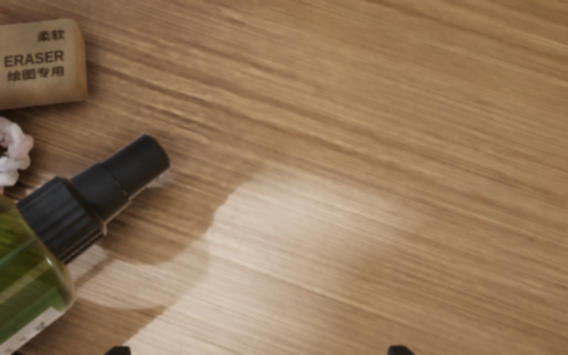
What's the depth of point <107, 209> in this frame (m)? 0.172m
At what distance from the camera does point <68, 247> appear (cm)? 16.7cm
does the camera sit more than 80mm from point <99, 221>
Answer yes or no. Yes
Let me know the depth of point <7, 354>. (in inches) 6.4in
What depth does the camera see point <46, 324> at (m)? 0.166m
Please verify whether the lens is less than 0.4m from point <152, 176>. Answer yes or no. Yes
